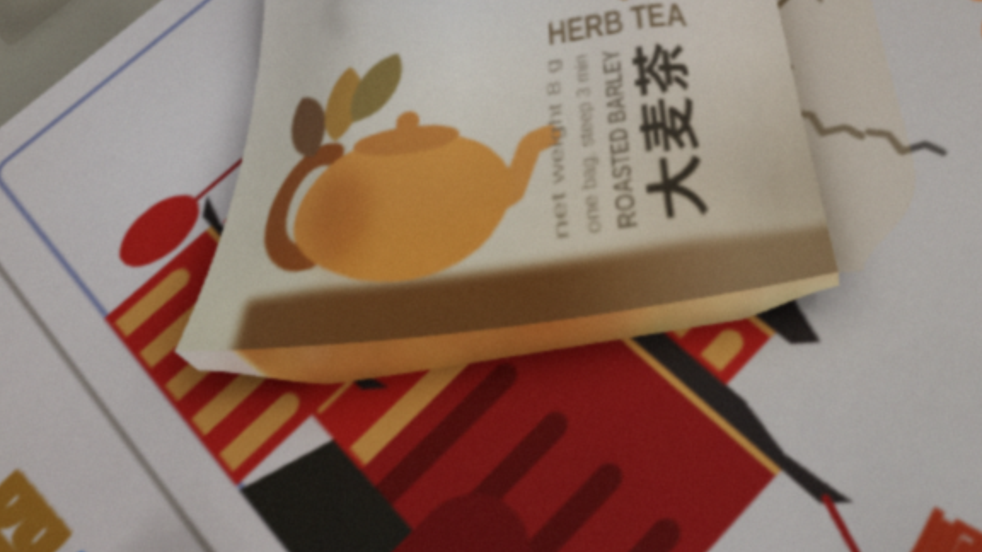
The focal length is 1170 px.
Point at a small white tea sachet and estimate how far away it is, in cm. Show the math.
Location: (386, 237)
Edge pixels: (235, 184), (889, 71)
Size in pixels = sqrt((889 - 235)^2 + (184 - 71)^2) = 664 px
Physical size: about 11.0 cm
Depth = focal length * physical size / size in pixels = 1170 * 11.0 / 664 = 19.4 cm
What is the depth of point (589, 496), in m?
0.166
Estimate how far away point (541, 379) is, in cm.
17.8
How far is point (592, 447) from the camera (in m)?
0.170
